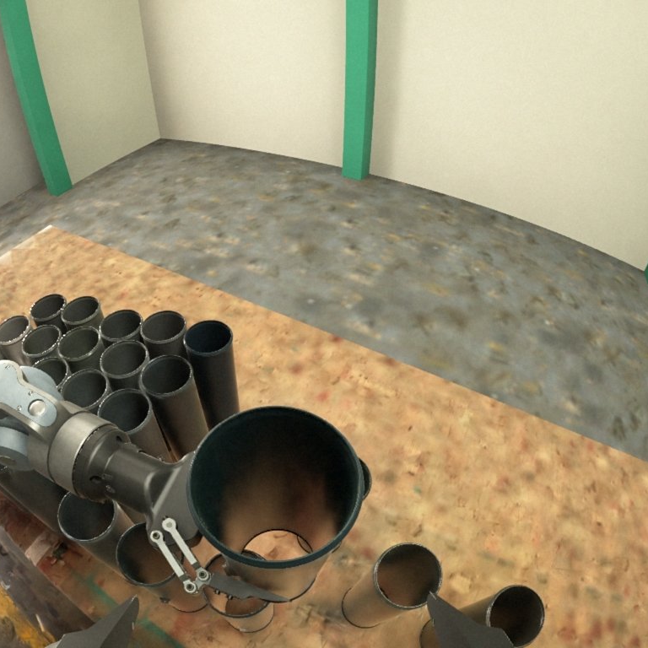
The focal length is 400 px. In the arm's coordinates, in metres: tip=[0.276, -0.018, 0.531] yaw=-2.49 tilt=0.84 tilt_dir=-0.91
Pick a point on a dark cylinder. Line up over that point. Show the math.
Dark cylinder: at (274, 472)
Where the gripper would land: (276, 643)
Gap right in the image ≈ -0.004 m
Gap up in the image ≈ 0.107 m
Image right, in the arm's axes = (cos(yaw), sin(yaw)) = (cos(-2.49), sin(-2.49)) = (-0.795, -0.606)
Image up, in the arm's axes = (-sin(yaw), cos(yaw)) = (0.606, -0.795)
Move = gap right × image right + gap up × image up = -0.004 × (-0.795, -0.606) + 0.107 × (0.606, -0.795) = (0.068, -0.083) m
Goal = tip + move = (0.276, -0.018) + (0.068, -0.083) = (0.344, -0.101) m
Length of the move = √(0.068² + (-0.083)²) = 0.107 m
Lined up to begin with (within 0.02 m)? 0.107 ≥ 0.02, so no
